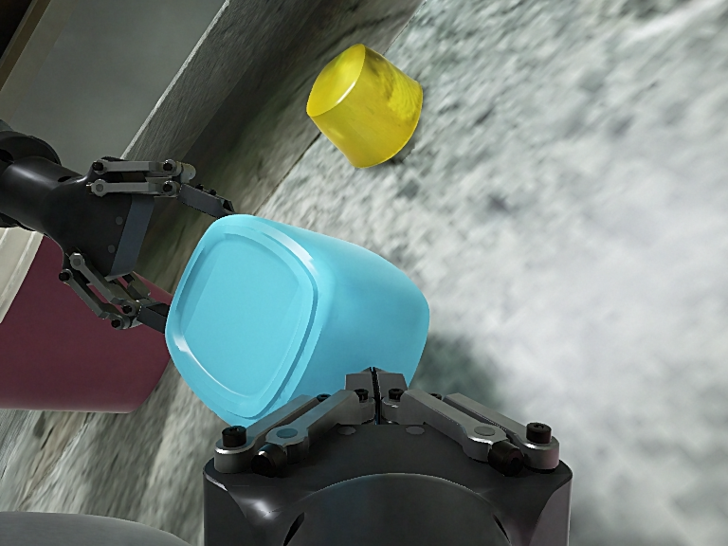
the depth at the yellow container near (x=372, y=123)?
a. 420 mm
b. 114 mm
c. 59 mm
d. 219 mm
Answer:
a. 420 mm
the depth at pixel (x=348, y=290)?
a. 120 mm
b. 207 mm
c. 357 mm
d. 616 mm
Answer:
b. 207 mm
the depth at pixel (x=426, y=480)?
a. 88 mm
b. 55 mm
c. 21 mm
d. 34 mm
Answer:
a. 88 mm
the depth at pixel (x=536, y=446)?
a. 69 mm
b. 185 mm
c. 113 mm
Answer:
c. 113 mm
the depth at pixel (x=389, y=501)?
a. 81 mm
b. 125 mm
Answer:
a. 81 mm
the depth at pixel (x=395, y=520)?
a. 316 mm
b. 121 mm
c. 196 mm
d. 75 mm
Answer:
d. 75 mm
